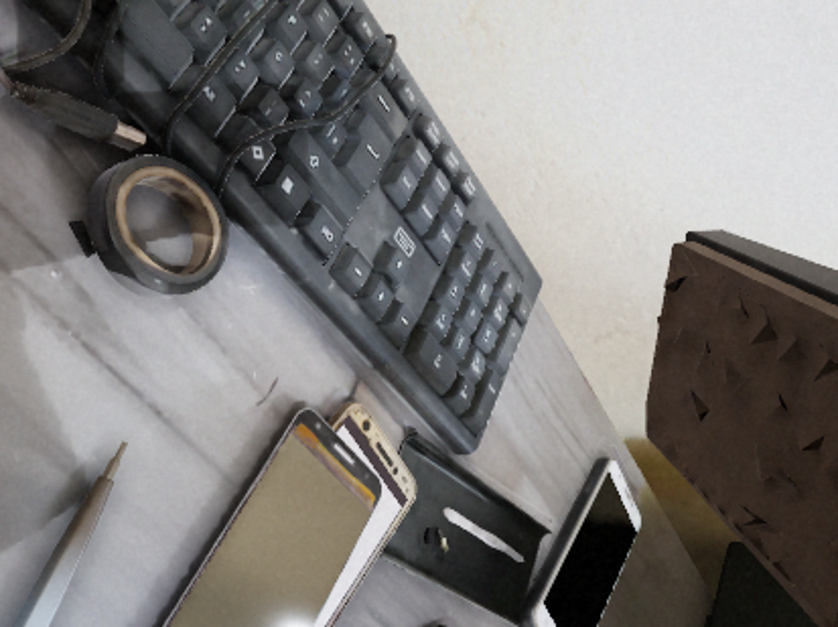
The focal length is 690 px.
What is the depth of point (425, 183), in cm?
35.0
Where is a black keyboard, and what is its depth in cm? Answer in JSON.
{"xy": [358, 179], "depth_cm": 31.2}
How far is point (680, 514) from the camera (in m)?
0.73
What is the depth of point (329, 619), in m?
0.32
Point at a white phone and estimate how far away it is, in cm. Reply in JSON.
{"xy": [591, 579], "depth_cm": 48.8}
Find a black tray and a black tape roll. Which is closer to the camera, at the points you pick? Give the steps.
Black tray: pixel (435, 473), depth: about 38.4 cm
Black tape roll: pixel (104, 218), depth: about 24.1 cm
Depths: 24.1 < 38.4
Closer to the camera: black tape roll
